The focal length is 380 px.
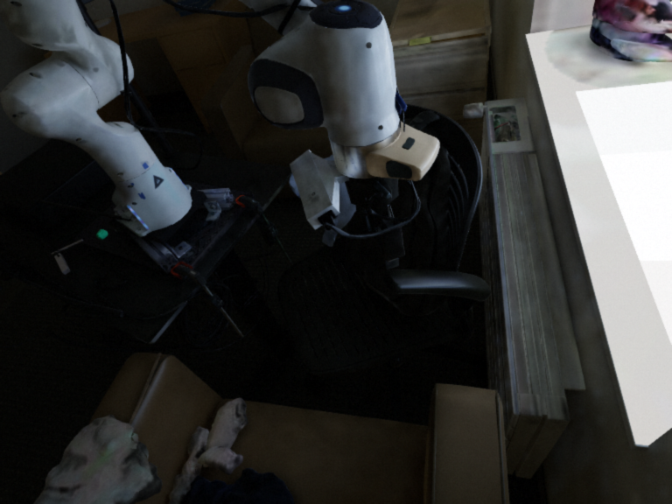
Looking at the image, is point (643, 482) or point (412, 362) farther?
point (412, 362)

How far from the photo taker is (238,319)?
1.722m

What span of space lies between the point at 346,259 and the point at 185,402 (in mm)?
595

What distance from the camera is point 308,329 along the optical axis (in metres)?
1.060

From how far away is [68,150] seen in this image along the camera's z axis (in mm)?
1338

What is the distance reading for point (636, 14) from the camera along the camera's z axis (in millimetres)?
946

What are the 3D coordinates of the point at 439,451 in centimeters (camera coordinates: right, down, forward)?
(16.2, 31.2, 60.0)

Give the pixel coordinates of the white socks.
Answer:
(209,454)

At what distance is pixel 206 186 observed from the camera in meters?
1.125

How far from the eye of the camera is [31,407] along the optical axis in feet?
5.469

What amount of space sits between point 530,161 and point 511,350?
62.1cm

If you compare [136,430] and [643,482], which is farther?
[136,430]

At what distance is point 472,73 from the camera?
1567 mm

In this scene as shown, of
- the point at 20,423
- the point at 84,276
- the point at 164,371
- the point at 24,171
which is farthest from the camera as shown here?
the point at 20,423

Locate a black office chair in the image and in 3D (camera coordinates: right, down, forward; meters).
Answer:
[381,313], at (0.128, 0.172, 1.068)

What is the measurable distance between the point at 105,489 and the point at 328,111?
72.6 cm

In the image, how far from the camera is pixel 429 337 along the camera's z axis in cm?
95.4

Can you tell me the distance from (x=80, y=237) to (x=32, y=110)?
1.739 ft

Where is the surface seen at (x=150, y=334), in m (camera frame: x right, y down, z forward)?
(-0.396, 0.177, 0.819)
